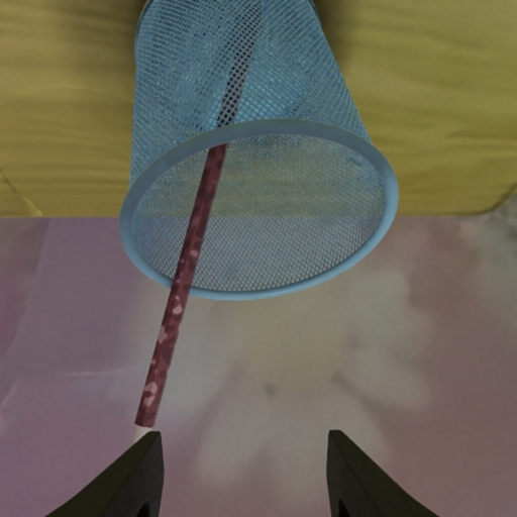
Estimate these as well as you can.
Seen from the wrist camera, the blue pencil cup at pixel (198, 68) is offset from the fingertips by 14 millimeters to the left.
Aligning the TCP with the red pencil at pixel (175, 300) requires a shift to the left.
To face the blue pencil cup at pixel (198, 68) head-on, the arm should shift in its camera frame up.
